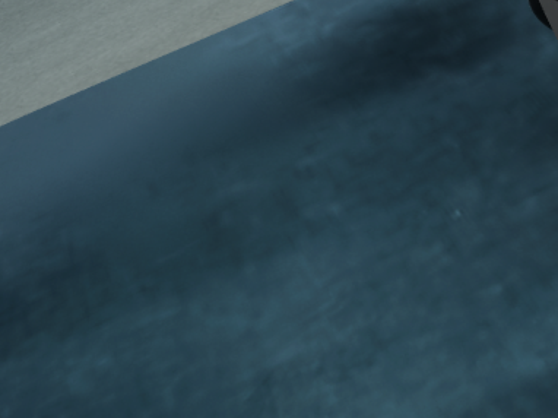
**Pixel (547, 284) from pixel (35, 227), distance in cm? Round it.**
~39cm

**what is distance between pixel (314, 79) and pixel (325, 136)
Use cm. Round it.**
~7cm

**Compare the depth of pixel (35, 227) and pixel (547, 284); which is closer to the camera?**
Pixel (547, 284)

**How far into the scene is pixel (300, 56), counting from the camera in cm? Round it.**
~83cm

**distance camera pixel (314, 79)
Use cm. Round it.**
~80cm

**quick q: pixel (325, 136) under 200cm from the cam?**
Yes

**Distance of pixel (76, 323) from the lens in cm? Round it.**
~69cm

